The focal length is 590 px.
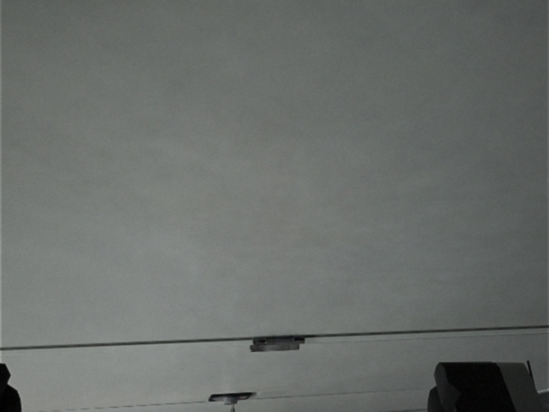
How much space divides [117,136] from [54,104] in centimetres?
3.5

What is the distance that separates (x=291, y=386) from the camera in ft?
3.953

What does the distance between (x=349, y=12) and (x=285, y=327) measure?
52.3cm

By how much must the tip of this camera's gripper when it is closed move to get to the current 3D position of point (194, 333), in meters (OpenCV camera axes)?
(-0.083, 0.116, 0.572)

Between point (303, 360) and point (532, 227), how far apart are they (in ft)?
1.811

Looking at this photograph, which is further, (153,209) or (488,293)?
(488,293)

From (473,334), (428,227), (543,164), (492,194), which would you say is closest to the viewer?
(543,164)

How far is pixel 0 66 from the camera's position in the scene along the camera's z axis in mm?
225

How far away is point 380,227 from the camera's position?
413mm

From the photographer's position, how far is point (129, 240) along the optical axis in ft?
1.315

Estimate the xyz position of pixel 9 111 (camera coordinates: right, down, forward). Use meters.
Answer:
(-0.113, -0.041, 0.252)

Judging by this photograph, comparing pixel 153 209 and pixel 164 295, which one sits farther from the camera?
pixel 164 295

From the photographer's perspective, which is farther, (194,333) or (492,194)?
(194,333)

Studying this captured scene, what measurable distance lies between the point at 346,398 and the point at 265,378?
0.505 m

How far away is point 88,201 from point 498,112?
22.6 centimetres

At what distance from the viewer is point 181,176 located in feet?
1.049

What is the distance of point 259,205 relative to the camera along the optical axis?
1.193 feet

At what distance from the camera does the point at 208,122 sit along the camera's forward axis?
272 millimetres

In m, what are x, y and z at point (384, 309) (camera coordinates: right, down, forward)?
(0.121, 0.113, 0.645)

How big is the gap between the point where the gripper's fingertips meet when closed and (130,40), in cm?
14.8

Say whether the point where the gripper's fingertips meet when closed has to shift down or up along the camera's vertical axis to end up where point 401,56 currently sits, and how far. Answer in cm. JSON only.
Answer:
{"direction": "up", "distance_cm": 9.3}

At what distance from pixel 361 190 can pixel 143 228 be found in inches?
5.62

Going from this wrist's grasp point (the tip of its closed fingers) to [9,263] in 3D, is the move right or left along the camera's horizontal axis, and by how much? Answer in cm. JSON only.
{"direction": "left", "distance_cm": 18.1}

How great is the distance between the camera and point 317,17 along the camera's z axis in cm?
21.4

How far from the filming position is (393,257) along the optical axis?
480mm

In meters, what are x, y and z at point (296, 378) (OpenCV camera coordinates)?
(0.041, 0.319, 1.094)

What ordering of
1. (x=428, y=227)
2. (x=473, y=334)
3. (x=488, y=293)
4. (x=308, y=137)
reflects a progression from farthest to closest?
(x=473, y=334) > (x=488, y=293) > (x=428, y=227) > (x=308, y=137)
